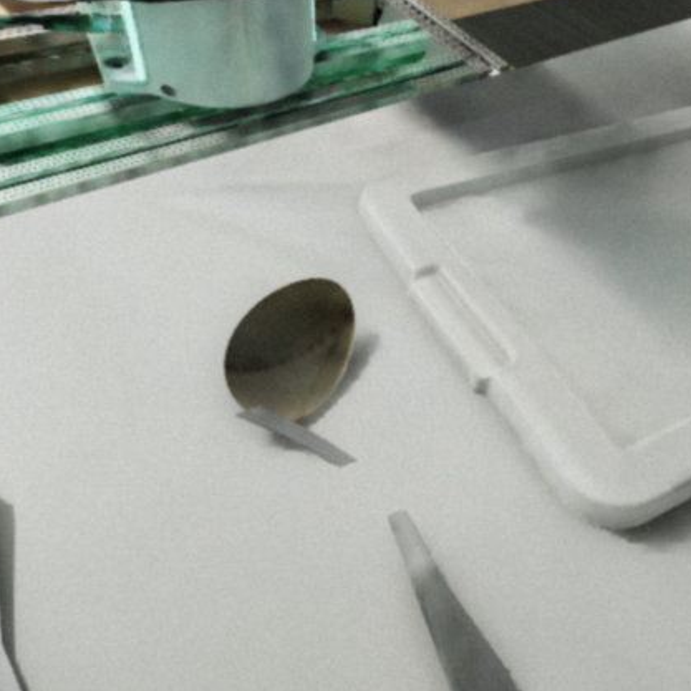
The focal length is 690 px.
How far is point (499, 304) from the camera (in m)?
0.312
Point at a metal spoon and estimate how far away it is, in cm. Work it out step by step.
Position in the image: (290, 343)
Endpoints: (223, 373), (344, 372)
Size in the image = sqrt((344 - 223)^2 + (373 - 372)^2) = 121 px
True size ≈ 4.7 cm
Depth = focal length * true size / size in the image = 690 * 4.7 / 121 = 26.8 cm
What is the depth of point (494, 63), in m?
0.665
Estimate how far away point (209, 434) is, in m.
0.253
